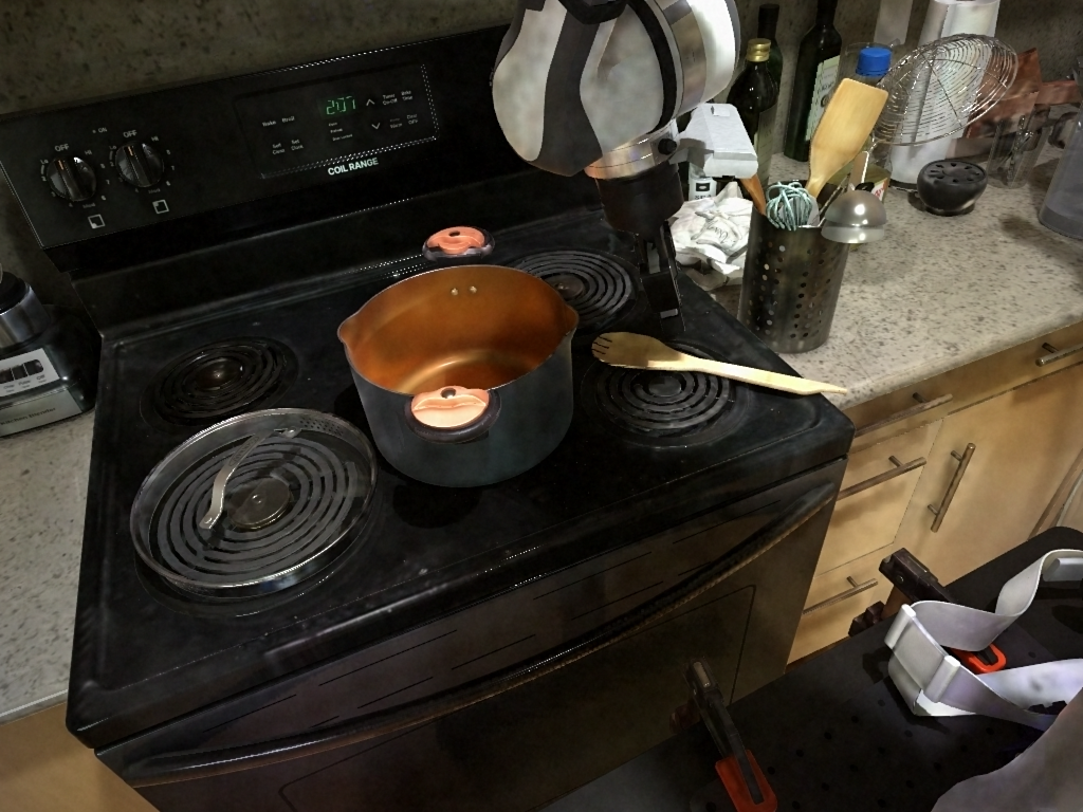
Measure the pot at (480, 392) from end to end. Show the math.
Real span ≈ 24.8 cm
Edges: (380, 451), (551, 285)
Span in pixels = sqrt((551 - 380)^2 + (451 - 285)^2) = 238 px
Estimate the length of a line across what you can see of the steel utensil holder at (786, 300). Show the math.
Real span ≈ 11.6 cm
Edges: (743, 271), (838, 294)
Span in pixels = sqrt((838 - 743)^2 + (294 - 271)^2) = 98 px
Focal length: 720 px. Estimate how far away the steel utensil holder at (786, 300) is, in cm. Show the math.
Distance = focal length * real span / span in pixels = 720 * 11.6 / 98 = 85.2 cm
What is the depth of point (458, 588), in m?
0.634
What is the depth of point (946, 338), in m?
0.908
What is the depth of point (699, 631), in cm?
87.1
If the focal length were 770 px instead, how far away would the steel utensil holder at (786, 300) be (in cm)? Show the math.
Distance = focal length * real span / span in pixels = 770 * 11.6 / 98 = 91.1 cm
